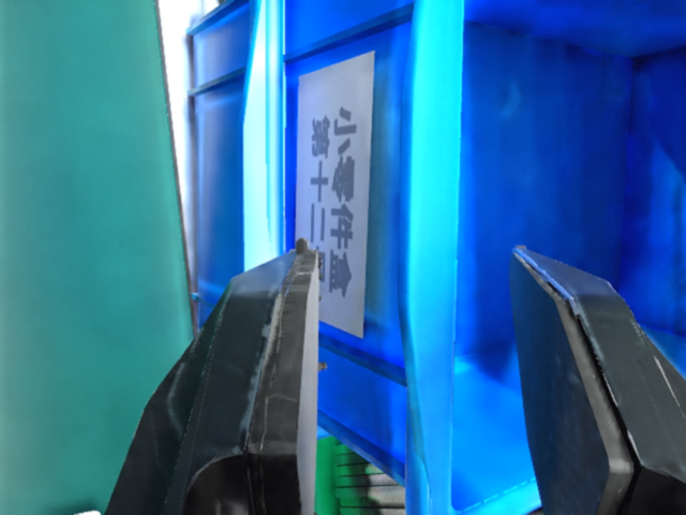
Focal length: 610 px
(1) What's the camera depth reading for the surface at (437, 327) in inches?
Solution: approximately 4.2 in
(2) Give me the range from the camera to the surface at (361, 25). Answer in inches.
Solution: approximately 4.7 in
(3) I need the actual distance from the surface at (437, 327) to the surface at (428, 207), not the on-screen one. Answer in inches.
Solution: approximately 0.8 in
